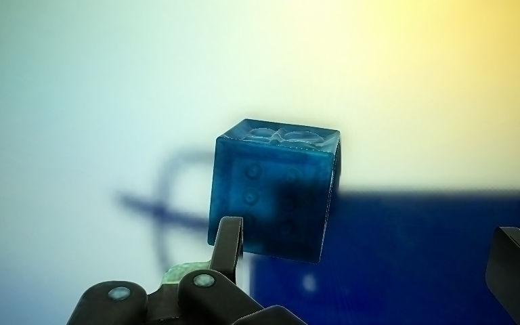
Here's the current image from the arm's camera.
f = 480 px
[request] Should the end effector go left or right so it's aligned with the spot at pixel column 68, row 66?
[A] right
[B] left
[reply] B
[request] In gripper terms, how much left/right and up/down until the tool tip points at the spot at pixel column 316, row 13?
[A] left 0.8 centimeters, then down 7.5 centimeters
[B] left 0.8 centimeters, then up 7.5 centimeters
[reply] B
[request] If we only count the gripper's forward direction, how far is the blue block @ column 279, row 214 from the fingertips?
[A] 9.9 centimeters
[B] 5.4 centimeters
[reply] B
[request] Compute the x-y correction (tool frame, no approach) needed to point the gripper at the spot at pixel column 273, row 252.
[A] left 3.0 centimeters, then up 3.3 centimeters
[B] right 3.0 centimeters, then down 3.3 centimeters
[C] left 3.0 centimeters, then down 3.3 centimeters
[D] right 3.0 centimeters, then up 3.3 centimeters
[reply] C
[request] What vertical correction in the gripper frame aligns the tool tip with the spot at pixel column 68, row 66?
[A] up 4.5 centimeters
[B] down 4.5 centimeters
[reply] A
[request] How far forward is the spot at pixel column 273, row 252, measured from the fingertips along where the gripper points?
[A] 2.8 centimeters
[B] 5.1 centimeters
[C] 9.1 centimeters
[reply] B
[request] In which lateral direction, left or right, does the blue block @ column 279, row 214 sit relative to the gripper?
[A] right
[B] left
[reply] B
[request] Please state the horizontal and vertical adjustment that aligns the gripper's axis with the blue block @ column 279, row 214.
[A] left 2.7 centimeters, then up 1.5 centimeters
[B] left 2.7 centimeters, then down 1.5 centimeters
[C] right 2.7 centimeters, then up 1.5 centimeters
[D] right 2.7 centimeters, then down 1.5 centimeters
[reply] B
